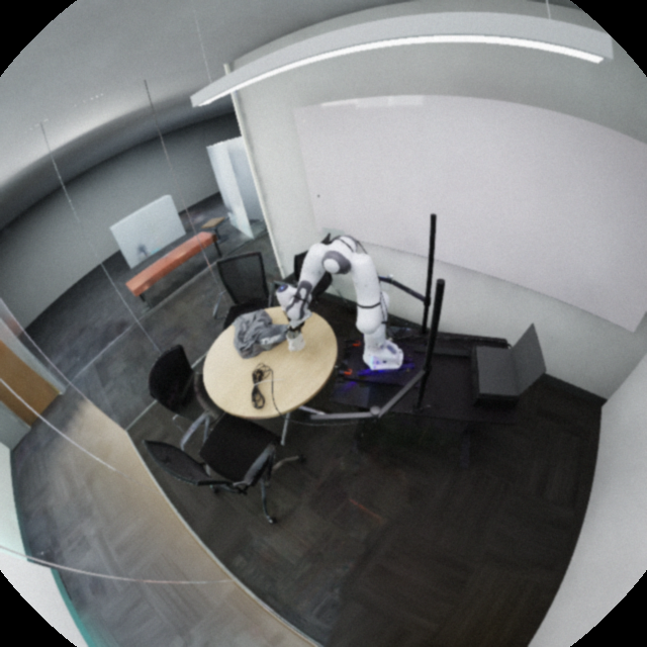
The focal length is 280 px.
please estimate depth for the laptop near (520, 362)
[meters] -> 1.20
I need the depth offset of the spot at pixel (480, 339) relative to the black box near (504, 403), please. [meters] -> 0.35
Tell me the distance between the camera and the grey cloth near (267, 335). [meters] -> 1.84
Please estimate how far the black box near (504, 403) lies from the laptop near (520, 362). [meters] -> 0.23
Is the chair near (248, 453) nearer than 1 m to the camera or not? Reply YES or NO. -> NO.
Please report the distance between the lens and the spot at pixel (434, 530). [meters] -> 1.39
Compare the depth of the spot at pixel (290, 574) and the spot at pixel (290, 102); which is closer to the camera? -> spot at pixel (290, 574)
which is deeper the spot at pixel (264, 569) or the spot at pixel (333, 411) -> spot at pixel (333, 411)
